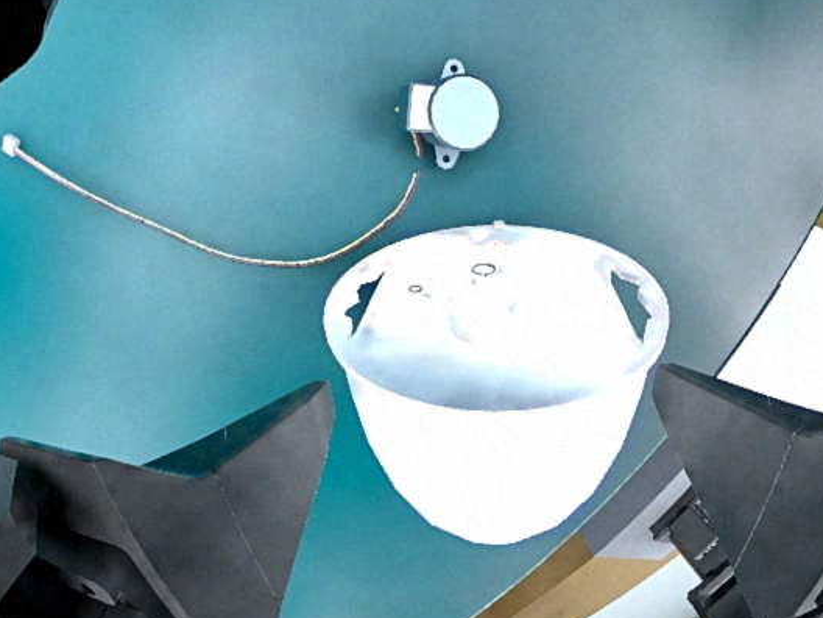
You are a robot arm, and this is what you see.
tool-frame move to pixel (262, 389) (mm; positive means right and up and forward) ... [-86, -23, 42]
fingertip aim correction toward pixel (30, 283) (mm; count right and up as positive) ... [-169, 31]
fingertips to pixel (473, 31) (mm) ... 114
